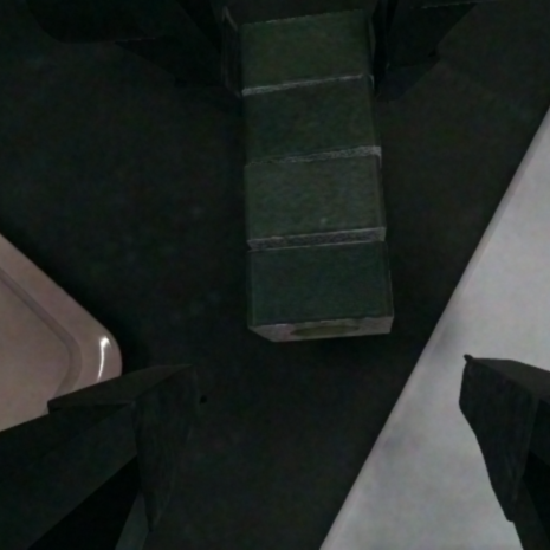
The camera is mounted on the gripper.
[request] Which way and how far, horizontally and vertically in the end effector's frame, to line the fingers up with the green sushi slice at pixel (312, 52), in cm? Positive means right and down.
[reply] [-0.4, -6.9]
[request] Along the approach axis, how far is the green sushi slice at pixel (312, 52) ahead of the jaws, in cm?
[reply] 6.2
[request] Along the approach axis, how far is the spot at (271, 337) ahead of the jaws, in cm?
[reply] 4.9
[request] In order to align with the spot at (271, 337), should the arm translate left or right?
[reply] left
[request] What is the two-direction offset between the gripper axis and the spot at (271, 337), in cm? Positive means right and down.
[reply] [-1.6, 1.1]
